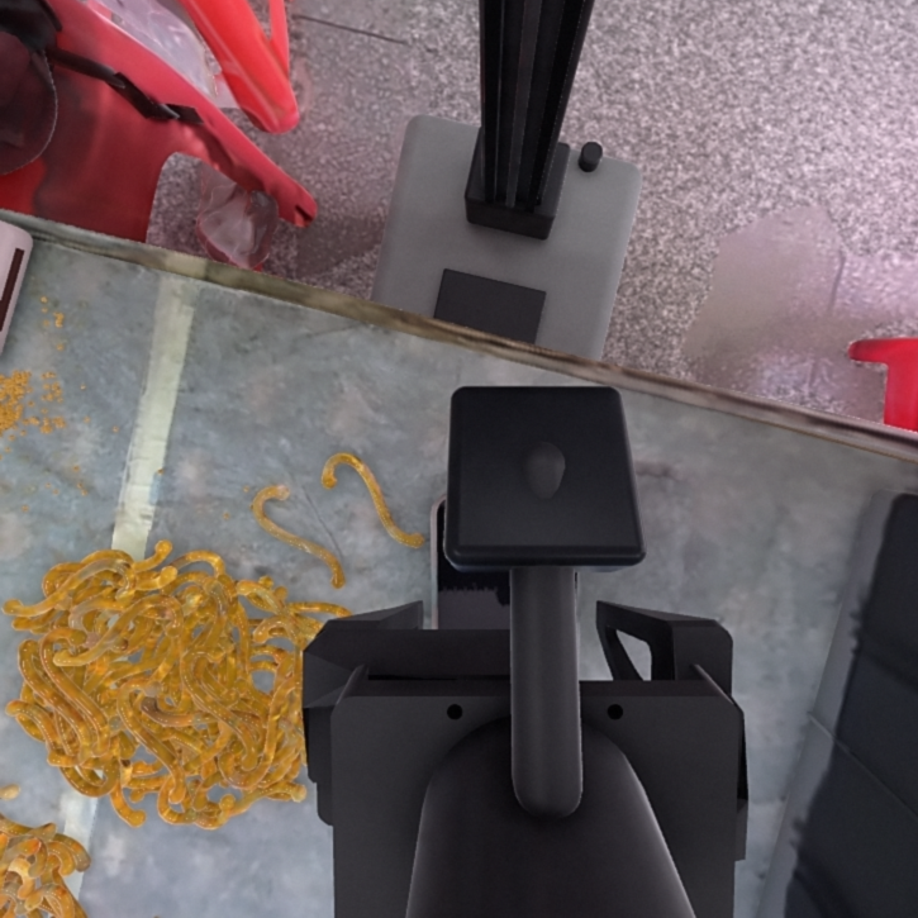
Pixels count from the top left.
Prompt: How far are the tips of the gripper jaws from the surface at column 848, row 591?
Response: 18.5 cm

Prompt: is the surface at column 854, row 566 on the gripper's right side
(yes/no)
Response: Yes

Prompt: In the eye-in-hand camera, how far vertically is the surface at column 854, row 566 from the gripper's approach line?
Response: Up: 2.0 cm

